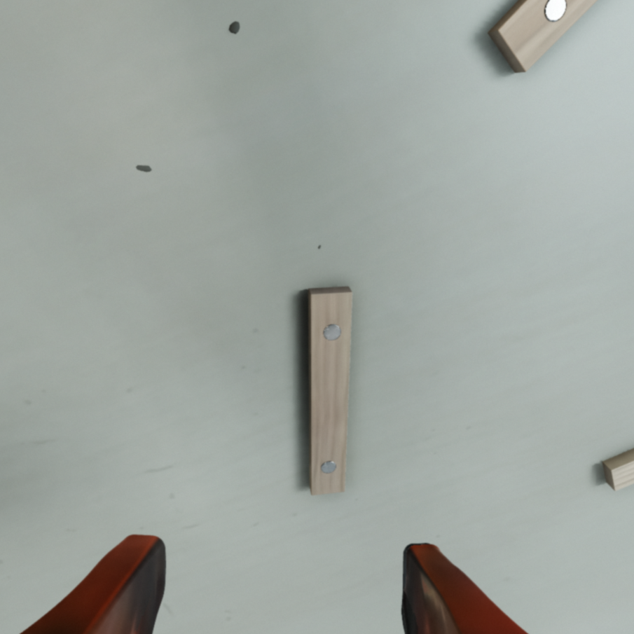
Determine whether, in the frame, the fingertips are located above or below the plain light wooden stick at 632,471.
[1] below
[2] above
[1]
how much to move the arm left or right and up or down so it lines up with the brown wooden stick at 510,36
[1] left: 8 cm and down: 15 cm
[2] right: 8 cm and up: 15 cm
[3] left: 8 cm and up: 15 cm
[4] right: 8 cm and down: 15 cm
[2]
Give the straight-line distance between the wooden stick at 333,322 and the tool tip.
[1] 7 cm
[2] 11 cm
[2]
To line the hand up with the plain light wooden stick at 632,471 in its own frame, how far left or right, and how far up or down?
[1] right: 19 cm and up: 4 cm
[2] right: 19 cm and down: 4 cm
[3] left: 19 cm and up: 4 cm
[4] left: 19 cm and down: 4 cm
[2]
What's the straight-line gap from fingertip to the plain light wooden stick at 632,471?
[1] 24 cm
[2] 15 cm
[1]
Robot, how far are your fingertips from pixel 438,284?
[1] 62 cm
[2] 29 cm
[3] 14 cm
[3]
